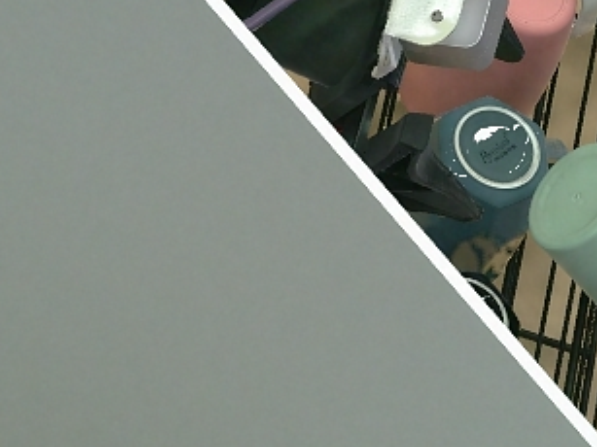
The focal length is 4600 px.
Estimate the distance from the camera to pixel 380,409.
The camera sees pixel 380,409 at a depth of 5.0 ft.
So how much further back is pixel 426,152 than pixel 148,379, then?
The additional distance from the camera to pixel 426,152, beyond pixel 148,379, is 1.6 ft.
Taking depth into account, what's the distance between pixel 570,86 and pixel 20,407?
As the crow flies, pixel 570,86 to pixel 20,407 is 3.3 ft.
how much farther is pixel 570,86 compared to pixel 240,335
How much farther pixel 570,86 is than pixel 240,335 from the camera: 3.6 ft.
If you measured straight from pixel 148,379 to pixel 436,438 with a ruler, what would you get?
The segment joining pixel 148,379 and pixel 436,438 has a length of 0.5 ft.
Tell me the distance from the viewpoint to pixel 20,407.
The scene depth at pixel 20,407 is 5.6 ft.
